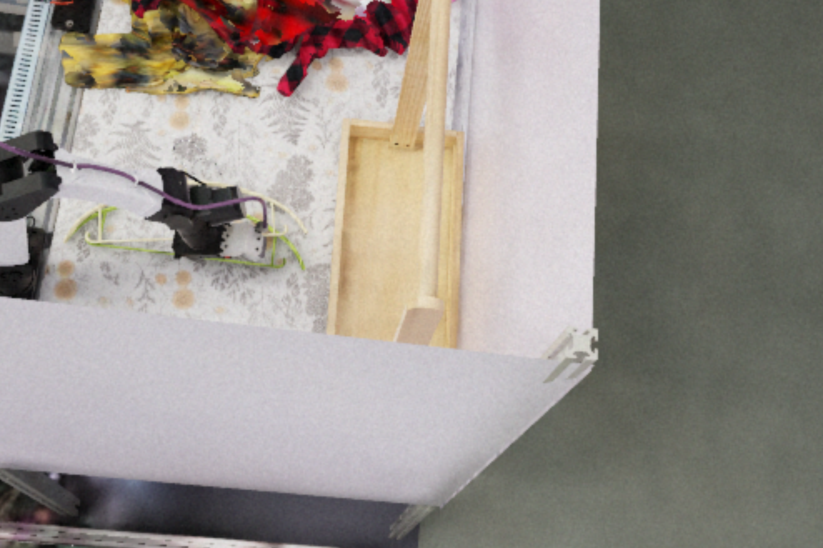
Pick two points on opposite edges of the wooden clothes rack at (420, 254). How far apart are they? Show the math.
True span ~ 23.6 cm
Edges: (340, 143), (462, 152)
Apparent span = sqrt((462 - 340)**2 + (152 - 143)**2) = 122 px
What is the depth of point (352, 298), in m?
1.873
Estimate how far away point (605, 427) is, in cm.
270.0
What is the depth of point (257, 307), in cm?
184.5
